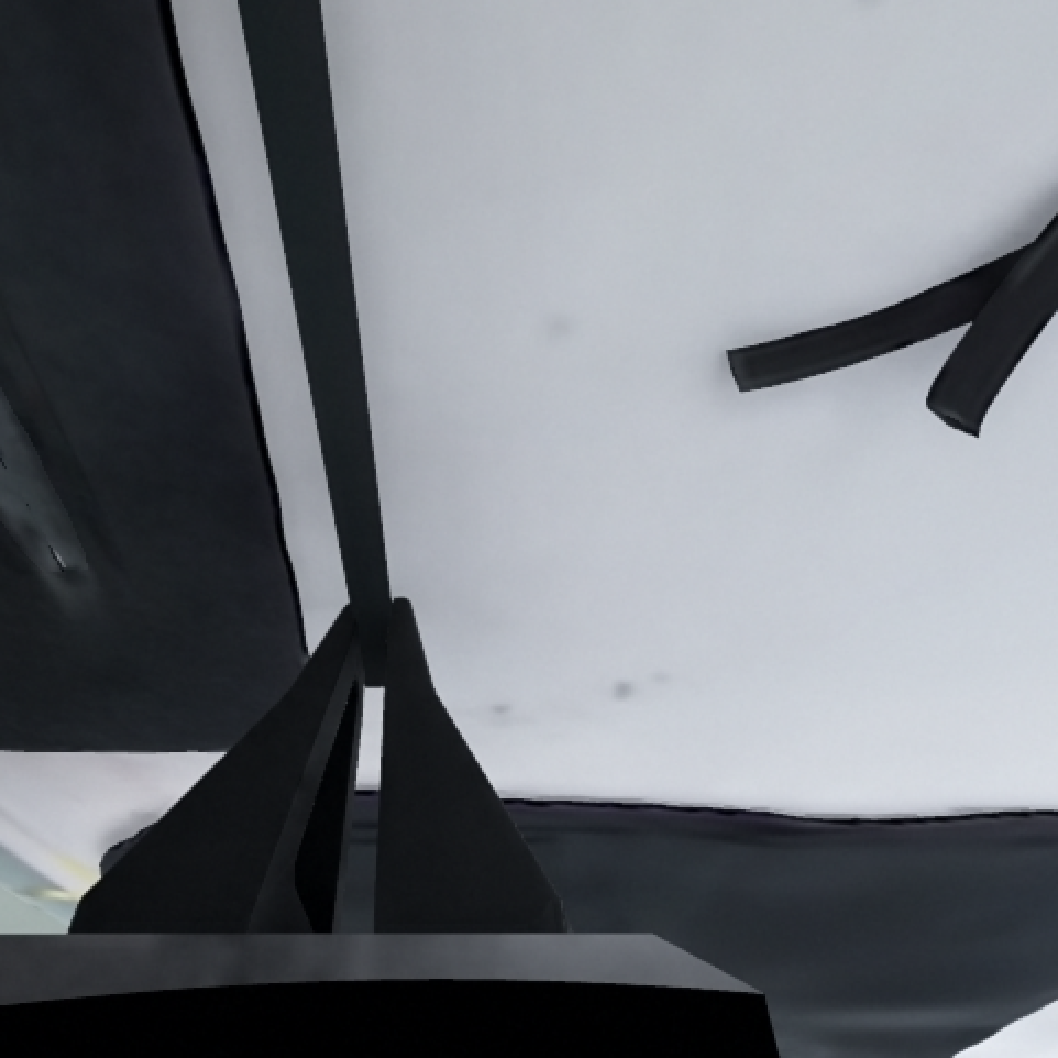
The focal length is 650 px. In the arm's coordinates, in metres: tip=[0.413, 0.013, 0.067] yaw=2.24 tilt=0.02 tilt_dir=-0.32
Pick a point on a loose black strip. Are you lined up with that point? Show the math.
Loose black strip: at (803, 359)
Going straight down, the gripper lands at: (387, 547)
Offset right in the picture ≈ 0.077 m
Offset up in the picture ≈ 0.052 m
Picture right, in the arm's axes = (cos(yaw), sin(yaw)) = (cos(2.24), sin(2.24)) = (-0.620, 0.784)
Picture up, in the arm's axes = (-sin(yaw), cos(yaw)) = (-0.784, -0.620)
Move = offset right × picture right + offset up × picture up = 0.077 × (-0.620, 0.784) + 0.052 × (-0.784, -0.620) = (-0.089, 0.028) m
Goal = tip + move = (0.413, 0.013) + (-0.089, 0.028) = (0.324, 0.041) m
Distance to move = √((-0.089)² + 0.028²) = 0.093 m
Lined up (within 0.02 m)? 0.093 ≥ 0.02, so no
